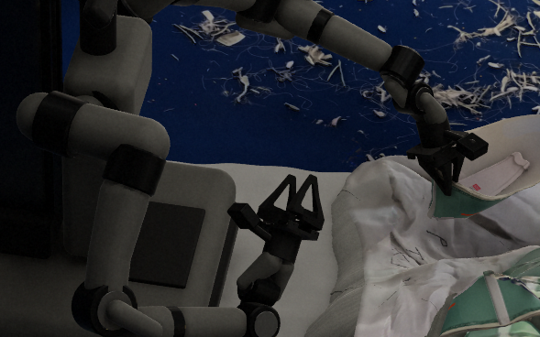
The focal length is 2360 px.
Q1. depth of point <29, 47>
[centimetres] Roughly is fine. Answer in JSON.
A1. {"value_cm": 378}

Q2. depth of point <537, 214>
[centimetres] Roughly is fine. Answer in JSON.
A2. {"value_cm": 441}

Q3. depth of point <1, 125>
[centimetres] Roughly is fine. Answer in JSON.
A3. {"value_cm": 390}

Q4. depth of point <443, 286>
[centimetres] Roughly is fine. Answer in JSON.
A4. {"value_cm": 408}

